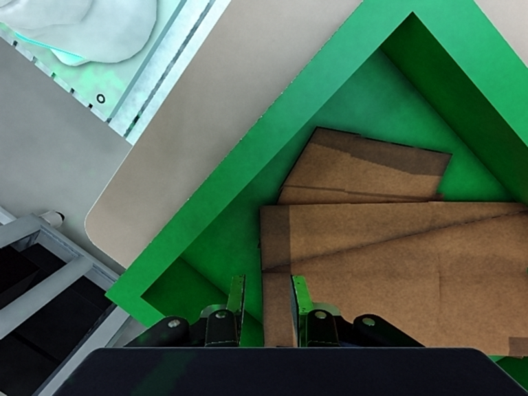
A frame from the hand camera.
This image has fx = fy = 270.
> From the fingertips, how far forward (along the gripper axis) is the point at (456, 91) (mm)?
Roughly 23mm.
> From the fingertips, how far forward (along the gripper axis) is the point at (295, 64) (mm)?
Roughly 80mm.
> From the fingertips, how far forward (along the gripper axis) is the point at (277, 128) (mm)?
Roughly 17mm.
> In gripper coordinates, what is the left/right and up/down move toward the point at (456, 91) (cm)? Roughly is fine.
Right by 12cm and up by 12cm.
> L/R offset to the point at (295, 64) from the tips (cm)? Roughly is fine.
Right by 2cm.
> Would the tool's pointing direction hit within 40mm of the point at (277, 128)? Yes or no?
No.
